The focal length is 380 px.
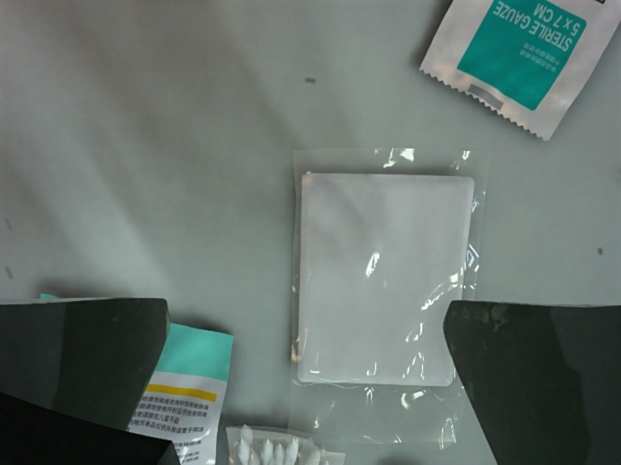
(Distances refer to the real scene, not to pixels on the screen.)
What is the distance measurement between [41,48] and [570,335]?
0.627ft

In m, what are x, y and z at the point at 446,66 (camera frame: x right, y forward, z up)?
(0.052, 0.142, 0.063)

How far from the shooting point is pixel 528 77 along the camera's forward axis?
0.141 metres

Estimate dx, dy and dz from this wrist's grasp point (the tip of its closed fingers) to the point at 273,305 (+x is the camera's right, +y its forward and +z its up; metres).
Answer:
(-0.016, 0.040, -0.012)

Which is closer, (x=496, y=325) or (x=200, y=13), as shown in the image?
(x=496, y=325)

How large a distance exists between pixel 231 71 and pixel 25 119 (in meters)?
0.083

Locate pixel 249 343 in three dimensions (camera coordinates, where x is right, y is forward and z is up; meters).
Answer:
(-0.026, 0.157, -0.046)

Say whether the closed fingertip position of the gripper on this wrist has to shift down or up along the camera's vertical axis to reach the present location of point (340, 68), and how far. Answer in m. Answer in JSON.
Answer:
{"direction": "up", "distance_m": 0.082}

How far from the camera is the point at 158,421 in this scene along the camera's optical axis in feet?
0.470

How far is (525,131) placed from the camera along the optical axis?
14.8 centimetres

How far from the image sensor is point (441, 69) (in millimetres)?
142

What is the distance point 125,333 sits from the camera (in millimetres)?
93

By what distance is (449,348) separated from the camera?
0.117 m

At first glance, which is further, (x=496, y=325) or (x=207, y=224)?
(x=207, y=224)

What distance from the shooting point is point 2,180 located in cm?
15.0

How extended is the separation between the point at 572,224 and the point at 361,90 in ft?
0.331

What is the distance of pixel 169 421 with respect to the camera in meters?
0.144

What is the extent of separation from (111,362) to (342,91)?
0.119m

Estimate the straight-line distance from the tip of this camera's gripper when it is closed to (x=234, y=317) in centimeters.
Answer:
5.5

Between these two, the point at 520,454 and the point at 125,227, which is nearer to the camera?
the point at 520,454

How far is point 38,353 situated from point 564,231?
175 mm

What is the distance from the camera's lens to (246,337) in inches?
6.17

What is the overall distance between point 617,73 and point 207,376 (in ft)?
0.659

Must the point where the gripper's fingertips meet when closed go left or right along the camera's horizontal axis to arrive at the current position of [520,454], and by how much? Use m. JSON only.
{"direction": "right", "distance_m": 0.044}

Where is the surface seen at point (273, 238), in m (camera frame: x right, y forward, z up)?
(-0.015, 0.153, -0.002)
